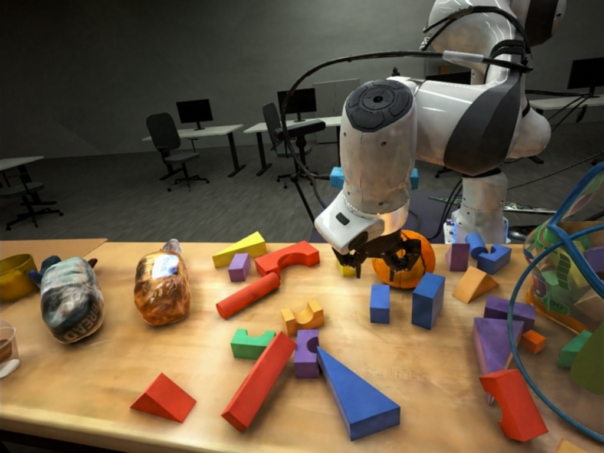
Depth estimate for the point at (531, 412), please. Use centimetres. No need to be exact. Use a full sentence.
Looking through the camera, the point at (531, 412) is about 42 cm away.
Range to the wrapped loaf seen at (69, 302), in centimetres? No need to be exact. Use a full sentence.
The distance from the camera to the wrapped loaf seen at (69, 302) comes out to 67 cm.
Depth comparison between the point at (370, 292) and the red triangle block seen at (177, 403): which is farther? Use a full sentence.
Between the point at (370, 292) and the red triangle block seen at (177, 403), the greater distance from the camera belongs to the point at (370, 292).
Please tell me the depth of the long red block seen at (256, 380) as seen from the camera. Use centimetres. No need to be exact. Use a full sentence.
Relative to the camera, the long red block seen at (256, 380) sits at a depth of 50 cm.
Report the depth difference of the point at (429, 252) with respect to the blue wedge block seen at (350, 390). Use centimetres. No need to be exact. Use a full sentence.
The distance from the camera to the point at (429, 252) minus the distance to the blue wedge block seen at (350, 390) comes out to 23 cm.
Depth reading at the small green arch block seen at (242, 348), in centimetres? No need to be exact. Use a full sentence.
The small green arch block seen at (242, 348) is at a depth of 60 cm.
Is the point at (506, 386) further back in the scene than the point at (96, 338)? (Y/N)
N
In terms of distance from the camera, by what margin does the point at (31, 286) exceed the point at (216, 416), in centimetres? No need to be exact. Use a full sentence.
The depth offset of the point at (31, 286) relative to the point at (216, 416) is 38 cm.
